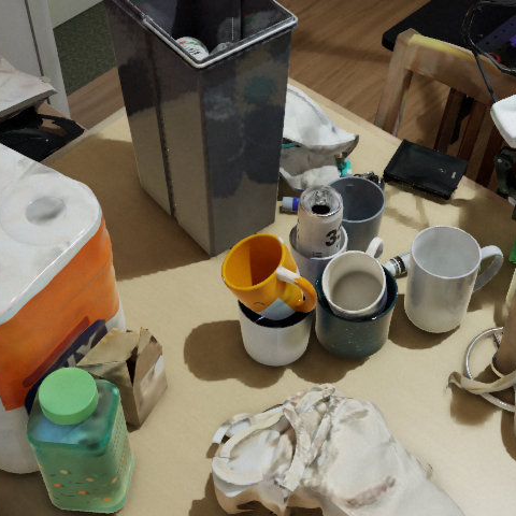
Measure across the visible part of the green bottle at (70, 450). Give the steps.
True span: about 10.8 cm
Edge pixels: (35, 458), (128, 438)
Span in pixels = sqrt((128 - 35)^2 + (458 - 438)^2) = 95 px
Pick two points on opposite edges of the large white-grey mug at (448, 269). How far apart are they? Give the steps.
True span: about 14.3 cm
Edge pixels: (420, 328), (467, 232)
Span in pixels = sqrt((467 - 420)^2 + (328 - 232)^2) = 107 px
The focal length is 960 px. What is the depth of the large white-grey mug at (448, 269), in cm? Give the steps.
Depth = focal length * true span / span in pixels = 960 * 14.3 / 107 = 128.3 cm
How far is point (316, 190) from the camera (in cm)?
122.6
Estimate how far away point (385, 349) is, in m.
1.253
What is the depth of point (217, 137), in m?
1.171
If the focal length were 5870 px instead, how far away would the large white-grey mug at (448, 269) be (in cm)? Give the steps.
Depth = focal length * true span / span in pixels = 5870 * 14.3 / 107 = 784.5 cm
